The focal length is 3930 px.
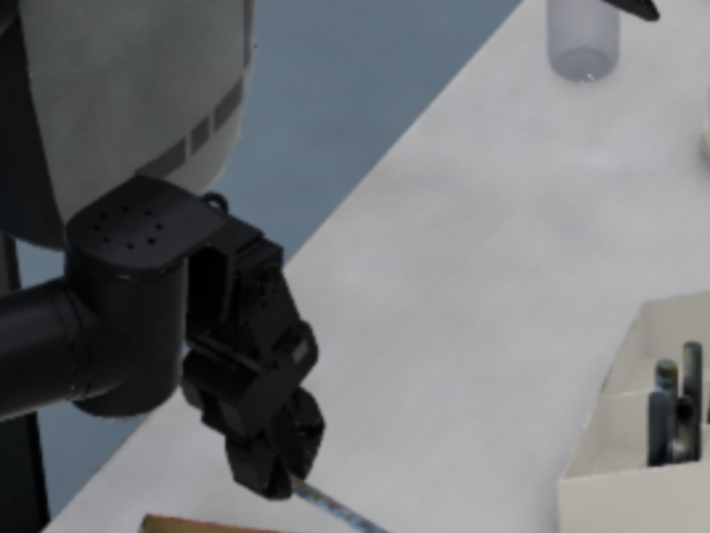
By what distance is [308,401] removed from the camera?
8.743 ft

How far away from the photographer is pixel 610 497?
9.554ft

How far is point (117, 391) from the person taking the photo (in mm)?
2441

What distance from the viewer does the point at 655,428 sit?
2.87m

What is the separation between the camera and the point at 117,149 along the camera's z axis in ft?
8.91

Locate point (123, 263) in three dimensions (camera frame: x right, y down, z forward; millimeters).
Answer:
(-141, -2, 2385)

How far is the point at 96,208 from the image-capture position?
243.3 cm

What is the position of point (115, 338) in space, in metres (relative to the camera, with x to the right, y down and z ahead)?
(-0.147, 0.044, 2.414)

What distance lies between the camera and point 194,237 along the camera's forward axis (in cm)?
241.6

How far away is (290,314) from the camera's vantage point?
2.53m

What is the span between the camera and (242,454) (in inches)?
104.16

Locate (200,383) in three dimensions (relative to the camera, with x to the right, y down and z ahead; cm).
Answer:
(-10.2, 7.7, 257.9)
